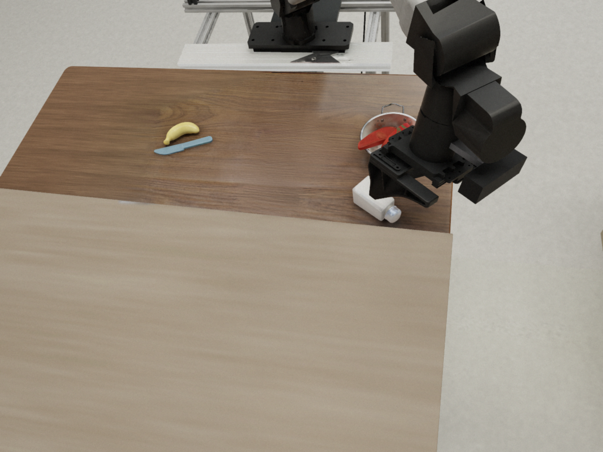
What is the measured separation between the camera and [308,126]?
3.045 ft

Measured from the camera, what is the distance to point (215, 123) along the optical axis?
963 mm

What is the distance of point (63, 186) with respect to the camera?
930 millimetres

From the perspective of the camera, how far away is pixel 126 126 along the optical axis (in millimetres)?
990

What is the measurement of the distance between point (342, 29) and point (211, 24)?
0.31 metres

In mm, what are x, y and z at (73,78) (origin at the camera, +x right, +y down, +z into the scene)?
(-461, -298, 1088)

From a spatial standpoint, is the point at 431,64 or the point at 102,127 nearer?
the point at 431,64

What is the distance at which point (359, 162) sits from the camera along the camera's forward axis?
2.856ft

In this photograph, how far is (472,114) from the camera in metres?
0.56

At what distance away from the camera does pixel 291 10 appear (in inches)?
36.55

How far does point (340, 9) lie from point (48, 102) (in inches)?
24.25

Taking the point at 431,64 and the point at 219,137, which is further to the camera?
the point at 219,137

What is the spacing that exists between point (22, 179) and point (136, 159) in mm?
209

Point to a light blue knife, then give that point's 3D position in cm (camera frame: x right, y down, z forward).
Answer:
(209, 139), at (-16.0, -15.1, 93.8)

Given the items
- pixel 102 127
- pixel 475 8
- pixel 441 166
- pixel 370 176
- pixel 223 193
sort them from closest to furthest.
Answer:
pixel 475 8
pixel 441 166
pixel 370 176
pixel 223 193
pixel 102 127

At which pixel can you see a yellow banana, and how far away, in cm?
(175, 133), 94.0 cm

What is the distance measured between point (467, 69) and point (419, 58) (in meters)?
0.05

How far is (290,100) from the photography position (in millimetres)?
969

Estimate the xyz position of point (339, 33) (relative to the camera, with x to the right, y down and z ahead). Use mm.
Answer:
(72, -365, 1023)
